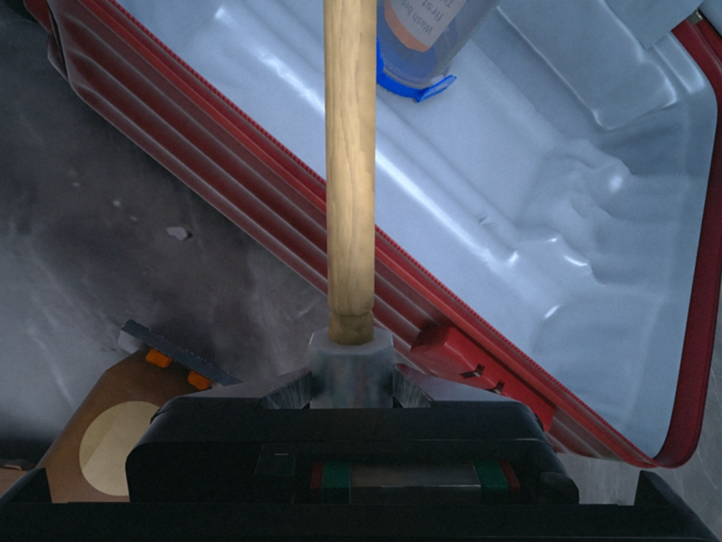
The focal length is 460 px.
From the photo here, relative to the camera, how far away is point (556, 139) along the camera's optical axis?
0.42 metres

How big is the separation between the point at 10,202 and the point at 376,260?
0.19 meters

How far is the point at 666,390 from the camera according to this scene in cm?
28.6

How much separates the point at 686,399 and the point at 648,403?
2.0cm

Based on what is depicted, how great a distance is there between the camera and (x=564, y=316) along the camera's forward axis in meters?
0.36

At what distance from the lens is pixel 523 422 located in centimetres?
8.0

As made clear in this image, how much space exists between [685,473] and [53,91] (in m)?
0.59

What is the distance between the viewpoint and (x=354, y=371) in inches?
5.34

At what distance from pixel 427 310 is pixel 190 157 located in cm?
14.1

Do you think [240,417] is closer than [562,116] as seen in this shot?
Yes

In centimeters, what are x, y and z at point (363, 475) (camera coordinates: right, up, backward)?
(0.0, -3.0, -6.9)

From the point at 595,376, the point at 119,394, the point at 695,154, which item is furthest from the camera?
the point at 695,154

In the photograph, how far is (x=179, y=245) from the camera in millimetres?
273

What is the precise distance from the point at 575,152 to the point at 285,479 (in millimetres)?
416

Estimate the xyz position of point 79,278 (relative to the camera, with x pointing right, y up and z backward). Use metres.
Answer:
(-0.147, -0.004, -0.244)

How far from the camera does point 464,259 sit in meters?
0.35

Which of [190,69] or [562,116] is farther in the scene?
[562,116]

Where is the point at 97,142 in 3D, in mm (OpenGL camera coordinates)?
(-151, 74, -266)

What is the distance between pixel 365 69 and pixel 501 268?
26.1 cm

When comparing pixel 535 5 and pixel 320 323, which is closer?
pixel 320 323

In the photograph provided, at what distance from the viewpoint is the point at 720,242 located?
0.34 metres

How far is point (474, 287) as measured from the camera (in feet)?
1.13

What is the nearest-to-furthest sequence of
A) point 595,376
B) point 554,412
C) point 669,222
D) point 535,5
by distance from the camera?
point 554,412 < point 595,376 < point 669,222 < point 535,5
